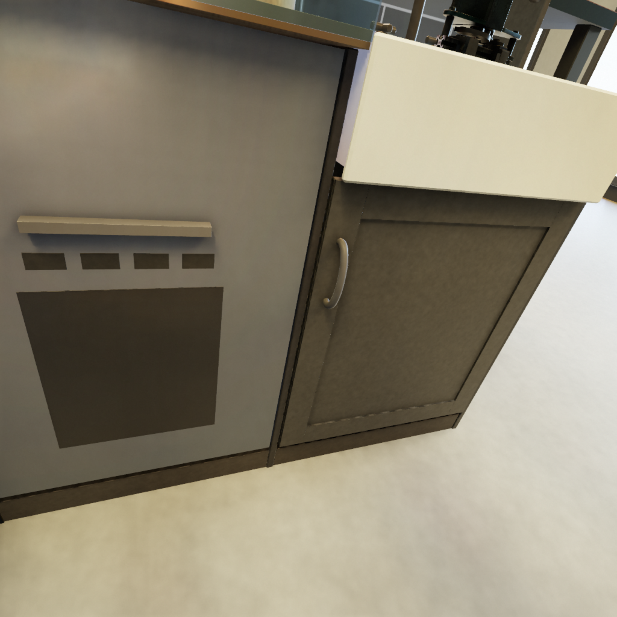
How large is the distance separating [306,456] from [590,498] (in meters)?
0.474

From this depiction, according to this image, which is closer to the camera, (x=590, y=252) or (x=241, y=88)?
(x=241, y=88)

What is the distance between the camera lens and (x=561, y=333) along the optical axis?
107.9 cm

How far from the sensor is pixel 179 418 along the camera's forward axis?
17.77 inches

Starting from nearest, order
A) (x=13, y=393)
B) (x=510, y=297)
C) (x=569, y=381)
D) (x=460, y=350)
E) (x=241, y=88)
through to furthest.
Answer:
(x=241, y=88)
(x=13, y=393)
(x=510, y=297)
(x=460, y=350)
(x=569, y=381)

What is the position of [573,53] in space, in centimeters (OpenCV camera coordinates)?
(61.0, -58.5, 88.5)

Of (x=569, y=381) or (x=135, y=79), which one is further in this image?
(x=569, y=381)

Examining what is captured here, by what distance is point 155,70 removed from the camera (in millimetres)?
258

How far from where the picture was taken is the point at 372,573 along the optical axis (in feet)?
1.569

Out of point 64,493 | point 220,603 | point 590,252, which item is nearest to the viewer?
point 220,603

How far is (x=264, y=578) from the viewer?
45.4cm

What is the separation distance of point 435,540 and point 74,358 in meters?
0.506

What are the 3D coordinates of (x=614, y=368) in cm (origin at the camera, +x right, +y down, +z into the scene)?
(77.7, 15.2, 97.6)

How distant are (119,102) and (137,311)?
17.3cm

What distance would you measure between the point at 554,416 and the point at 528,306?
0.490m

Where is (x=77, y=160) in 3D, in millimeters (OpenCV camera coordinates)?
(-163, -105, 272)

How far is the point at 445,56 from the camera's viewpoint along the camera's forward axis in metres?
0.296

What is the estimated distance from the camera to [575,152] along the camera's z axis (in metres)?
0.396

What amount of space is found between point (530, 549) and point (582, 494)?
17.0 centimetres

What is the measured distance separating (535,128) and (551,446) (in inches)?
23.54

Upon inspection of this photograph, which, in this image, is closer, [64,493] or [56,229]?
[56,229]

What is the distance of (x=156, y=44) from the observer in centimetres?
25.1

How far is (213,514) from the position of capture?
0.504 m
